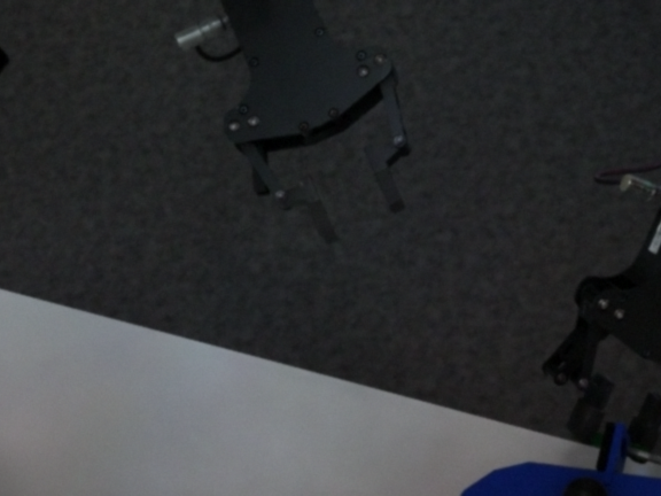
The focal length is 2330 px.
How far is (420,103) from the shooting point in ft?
7.745

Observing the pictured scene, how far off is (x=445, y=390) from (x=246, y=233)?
0.291m

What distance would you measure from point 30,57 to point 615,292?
1498mm

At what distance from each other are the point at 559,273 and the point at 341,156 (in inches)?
10.91

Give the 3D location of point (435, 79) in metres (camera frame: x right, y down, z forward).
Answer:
(0.107, -0.171, 2.371)

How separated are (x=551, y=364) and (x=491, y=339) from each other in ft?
3.385

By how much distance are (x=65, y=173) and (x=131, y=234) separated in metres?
0.119

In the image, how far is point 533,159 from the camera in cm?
228.6

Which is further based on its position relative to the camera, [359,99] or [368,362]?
[368,362]

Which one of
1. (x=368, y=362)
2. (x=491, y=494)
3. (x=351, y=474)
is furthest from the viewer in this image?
(x=368, y=362)

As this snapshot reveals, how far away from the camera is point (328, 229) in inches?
45.30

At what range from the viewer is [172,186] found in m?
2.397

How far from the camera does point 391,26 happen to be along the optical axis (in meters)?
2.423

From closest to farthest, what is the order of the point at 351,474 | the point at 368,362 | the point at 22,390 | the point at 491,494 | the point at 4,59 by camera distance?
1. the point at 491,494
2. the point at 351,474
3. the point at 22,390
4. the point at 368,362
5. the point at 4,59

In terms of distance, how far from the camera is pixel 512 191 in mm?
2273

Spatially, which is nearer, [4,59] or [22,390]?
[22,390]

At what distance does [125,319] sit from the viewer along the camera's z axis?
2.327 metres

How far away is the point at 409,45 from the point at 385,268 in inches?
10.47

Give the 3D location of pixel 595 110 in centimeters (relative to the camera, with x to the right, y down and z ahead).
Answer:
(25.9, -13.4, 229.4)

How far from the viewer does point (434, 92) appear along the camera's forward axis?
2.363 meters

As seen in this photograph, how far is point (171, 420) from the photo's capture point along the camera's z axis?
1357 mm

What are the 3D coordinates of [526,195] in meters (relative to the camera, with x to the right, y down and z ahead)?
(0.190, -0.051, 2.266)

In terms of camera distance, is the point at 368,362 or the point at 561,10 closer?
the point at 368,362
